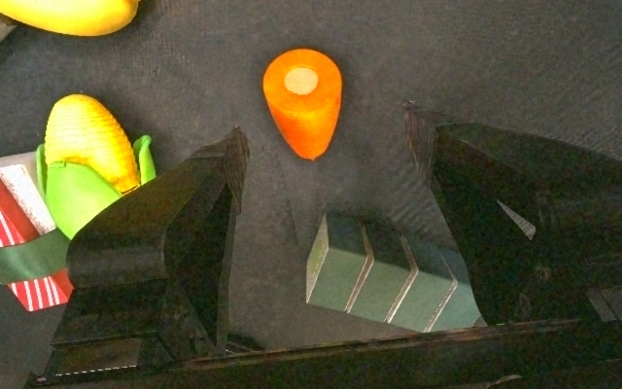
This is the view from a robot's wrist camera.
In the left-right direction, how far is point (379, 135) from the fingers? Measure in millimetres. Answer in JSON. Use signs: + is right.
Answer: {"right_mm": 33}
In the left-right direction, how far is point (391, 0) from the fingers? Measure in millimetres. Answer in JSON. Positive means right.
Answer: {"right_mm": 35}
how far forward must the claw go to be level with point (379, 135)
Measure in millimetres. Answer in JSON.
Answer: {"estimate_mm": 48}
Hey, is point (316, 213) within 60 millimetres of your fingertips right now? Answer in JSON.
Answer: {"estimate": false}
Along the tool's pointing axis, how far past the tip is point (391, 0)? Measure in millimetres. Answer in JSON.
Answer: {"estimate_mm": 69}
